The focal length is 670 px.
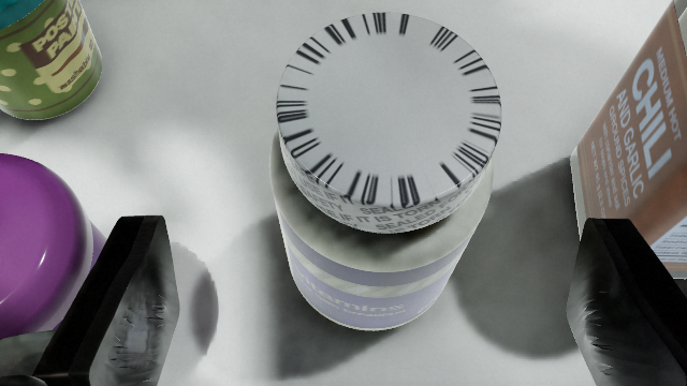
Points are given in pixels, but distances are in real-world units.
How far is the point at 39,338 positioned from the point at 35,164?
0.216ft

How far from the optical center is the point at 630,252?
0.329ft

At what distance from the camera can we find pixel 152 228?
0.105 meters

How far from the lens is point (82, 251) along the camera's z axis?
13.7 cm

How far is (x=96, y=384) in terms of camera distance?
8.1cm

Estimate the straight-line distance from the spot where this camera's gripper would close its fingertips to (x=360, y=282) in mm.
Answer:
21

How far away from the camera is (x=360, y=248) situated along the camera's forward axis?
0.414 ft

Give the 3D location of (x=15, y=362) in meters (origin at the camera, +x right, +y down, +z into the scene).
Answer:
(-0.041, 0.021, 0.084)

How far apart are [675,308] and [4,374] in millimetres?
87

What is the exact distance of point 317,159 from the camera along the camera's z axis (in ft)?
0.369

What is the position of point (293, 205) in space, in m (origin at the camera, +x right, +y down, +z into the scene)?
(-0.010, 0.002, 0.130)

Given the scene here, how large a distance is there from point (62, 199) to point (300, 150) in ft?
0.188

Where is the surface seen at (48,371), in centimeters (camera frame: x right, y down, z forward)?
(-3.5, 2.1, 7.9)

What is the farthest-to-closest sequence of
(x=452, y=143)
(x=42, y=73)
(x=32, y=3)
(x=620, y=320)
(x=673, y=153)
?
(x=42, y=73)
(x=32, y=3)
(x=673, y=153)
(x=452, y=143)
(x=620, y=320)

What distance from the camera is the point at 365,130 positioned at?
115 millimetres

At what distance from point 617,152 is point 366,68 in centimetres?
7.9

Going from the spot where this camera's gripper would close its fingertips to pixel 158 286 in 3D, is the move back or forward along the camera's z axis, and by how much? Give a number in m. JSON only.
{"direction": "back", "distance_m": 0.018}

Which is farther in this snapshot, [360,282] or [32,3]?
[32,3]

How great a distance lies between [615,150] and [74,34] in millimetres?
151

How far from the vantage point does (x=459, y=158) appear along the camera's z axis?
4.44 inches

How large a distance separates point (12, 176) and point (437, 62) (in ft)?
0.294

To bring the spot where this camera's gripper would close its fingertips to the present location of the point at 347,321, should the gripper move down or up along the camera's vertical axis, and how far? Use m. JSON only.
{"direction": "down", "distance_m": 0.026}

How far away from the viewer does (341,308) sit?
0.539 ft

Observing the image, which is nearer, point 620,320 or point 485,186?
point 620,320

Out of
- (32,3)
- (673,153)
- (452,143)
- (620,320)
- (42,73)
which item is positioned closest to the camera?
(620,320)

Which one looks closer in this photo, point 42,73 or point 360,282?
point 360,282

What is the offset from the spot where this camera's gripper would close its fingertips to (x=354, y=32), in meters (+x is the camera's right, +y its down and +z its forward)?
(-0.003, -0.038, 0.002)
